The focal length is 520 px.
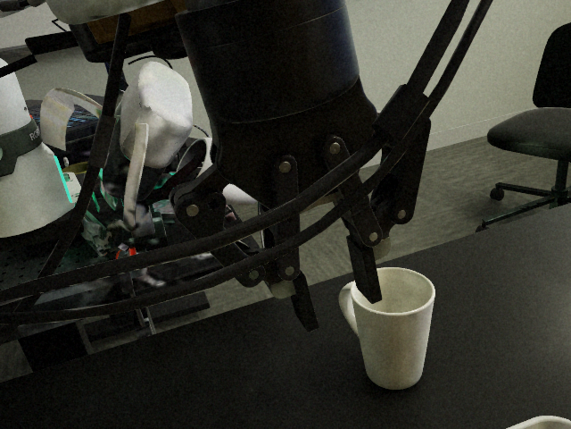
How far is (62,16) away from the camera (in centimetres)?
17.2

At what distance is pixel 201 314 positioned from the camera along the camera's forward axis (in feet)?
6.390

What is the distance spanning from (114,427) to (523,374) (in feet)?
1.414

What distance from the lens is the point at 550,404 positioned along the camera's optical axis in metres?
0.508

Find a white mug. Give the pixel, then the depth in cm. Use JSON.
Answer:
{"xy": [394, 316], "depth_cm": 48.8}

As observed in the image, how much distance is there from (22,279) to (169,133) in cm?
29.8

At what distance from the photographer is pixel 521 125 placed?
6.676ft

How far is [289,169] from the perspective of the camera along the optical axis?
244 millimetres

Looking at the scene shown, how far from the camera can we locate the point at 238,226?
0.184 meters

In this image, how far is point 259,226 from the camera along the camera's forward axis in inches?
7.22

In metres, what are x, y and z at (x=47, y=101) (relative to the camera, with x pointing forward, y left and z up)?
(0.708, 0.322, 0.153)

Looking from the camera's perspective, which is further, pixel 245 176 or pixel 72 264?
pixel 72 264

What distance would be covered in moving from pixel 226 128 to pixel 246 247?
7.3 cm

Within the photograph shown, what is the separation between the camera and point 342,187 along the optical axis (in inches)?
10.09

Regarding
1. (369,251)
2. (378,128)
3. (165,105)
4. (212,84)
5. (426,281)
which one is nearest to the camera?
(378,128)

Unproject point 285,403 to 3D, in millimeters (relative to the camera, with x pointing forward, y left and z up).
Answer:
(549, 0, -198)

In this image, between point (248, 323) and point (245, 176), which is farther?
point (248, 323)

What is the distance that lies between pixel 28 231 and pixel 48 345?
16.6 centimetres
